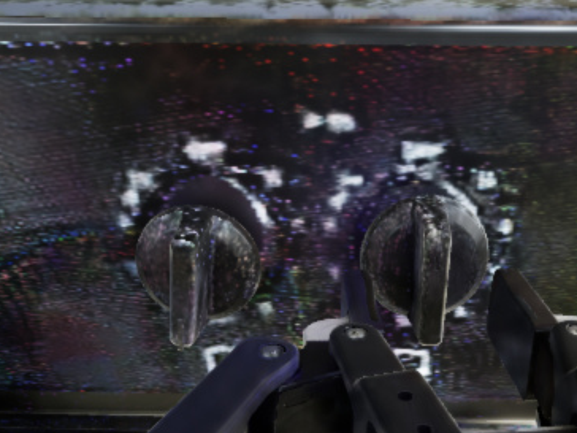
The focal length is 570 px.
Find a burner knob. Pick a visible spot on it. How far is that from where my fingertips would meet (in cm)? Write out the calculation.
Where the fingertips would meet: at (427, 297), depth ≈ 17.2 cm
Burner knob: at (419, 249), depth ≈ 17.5 cm
Forward = object depth - fingertip depth = 17.5 - 17.2 = 0.3 cm
Right of the fingertips ≈ -0.2 cm
Down from the fingertips ≈ -1.5 cm
Distance = sqrt(forward^2 + right^2 + down^2) = sqrt(0.3^2 + (-0.2)^2 + (-1.5)^2) = 1.5 cm
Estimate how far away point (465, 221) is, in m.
0.180
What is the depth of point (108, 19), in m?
0.177
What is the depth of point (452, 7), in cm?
17.8
